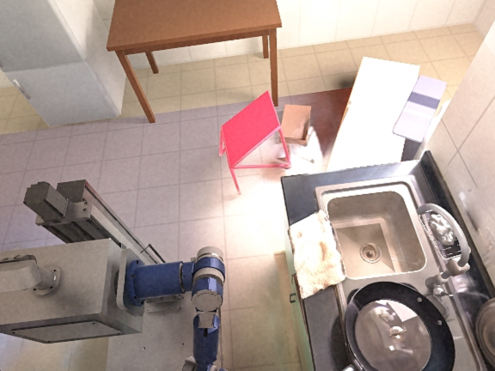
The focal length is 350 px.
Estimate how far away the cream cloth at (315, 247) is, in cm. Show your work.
Real size ≈ 29.0 cm
Edge pixels: (309, 216), (324, 289)
Apparent size = √((324 − 309)² + (289 − 216)²) = 75 px
Distance from the camera = focal length × real size ÷ apparent size = 350 × 29.0 ÷ 75 = 135.3 cm
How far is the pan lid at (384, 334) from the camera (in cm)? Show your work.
Real size ≈ 24.4 cm
Edge pixels: (354, 334), (429, 334)
Apparent size = 429 − 354 = 75 px
Distance from the camera = focal length × real size ÷ apparent size = 350 × 24.4 ÷ 75 = 113.9 cm
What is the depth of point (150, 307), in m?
1.672
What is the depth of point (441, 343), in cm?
112.2
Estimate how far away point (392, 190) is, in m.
1.446
